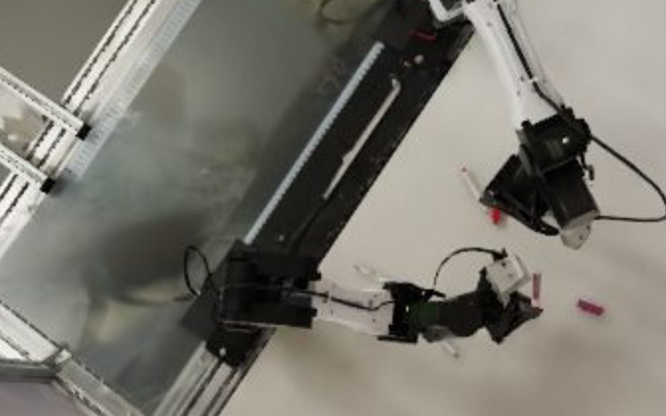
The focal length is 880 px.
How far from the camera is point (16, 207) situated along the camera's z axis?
163.5cm

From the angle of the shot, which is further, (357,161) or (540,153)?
(357,161)

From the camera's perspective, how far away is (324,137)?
155.3 centimetres

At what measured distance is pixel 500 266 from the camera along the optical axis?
1251 mm

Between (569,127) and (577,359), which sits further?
(577,359)

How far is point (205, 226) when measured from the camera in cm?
156.0

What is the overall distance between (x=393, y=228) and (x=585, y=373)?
0.391 m

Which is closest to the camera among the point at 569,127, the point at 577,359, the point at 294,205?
the point at 569,127

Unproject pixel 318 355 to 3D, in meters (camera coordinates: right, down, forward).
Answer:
(-0.026, 0.251, 1.478)

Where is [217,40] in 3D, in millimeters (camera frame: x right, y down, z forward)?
(-216, -311, 1635)

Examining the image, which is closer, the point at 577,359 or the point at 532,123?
the point at 532,123

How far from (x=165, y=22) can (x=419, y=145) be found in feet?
1.777

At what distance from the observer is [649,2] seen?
151.2cm

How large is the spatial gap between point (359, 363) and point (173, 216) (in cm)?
42.8

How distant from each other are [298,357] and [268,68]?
527mm

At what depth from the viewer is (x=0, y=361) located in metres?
1.404

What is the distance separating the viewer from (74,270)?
1.586 meters

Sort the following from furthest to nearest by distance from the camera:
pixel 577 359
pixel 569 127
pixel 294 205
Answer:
pixel 294 205 > pixel 577 359 > pixel 569 127

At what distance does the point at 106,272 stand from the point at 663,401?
0.966 metres

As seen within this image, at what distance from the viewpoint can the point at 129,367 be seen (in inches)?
60.15

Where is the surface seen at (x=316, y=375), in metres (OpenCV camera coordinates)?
(-0.029, 0.283, 1.472)

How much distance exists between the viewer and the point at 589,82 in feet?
4.921

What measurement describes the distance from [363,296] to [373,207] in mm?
351
